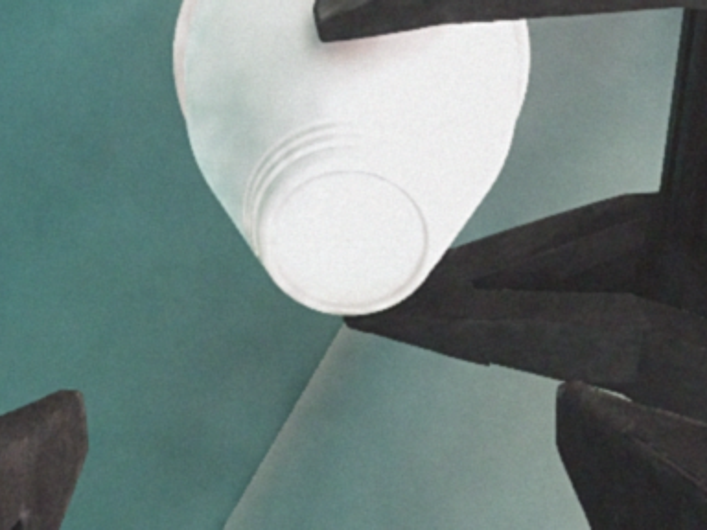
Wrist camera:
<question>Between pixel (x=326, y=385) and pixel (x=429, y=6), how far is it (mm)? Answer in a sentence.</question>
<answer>The distance is about 205 millimeters.</answer>
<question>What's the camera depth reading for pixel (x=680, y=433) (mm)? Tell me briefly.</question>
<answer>130 millimeters or so.</answer>
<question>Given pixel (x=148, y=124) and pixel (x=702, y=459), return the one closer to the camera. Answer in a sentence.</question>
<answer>Pixel (x=702, y=459) sits closer.</answer>
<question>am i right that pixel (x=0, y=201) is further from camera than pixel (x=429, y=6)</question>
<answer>yes</answer>
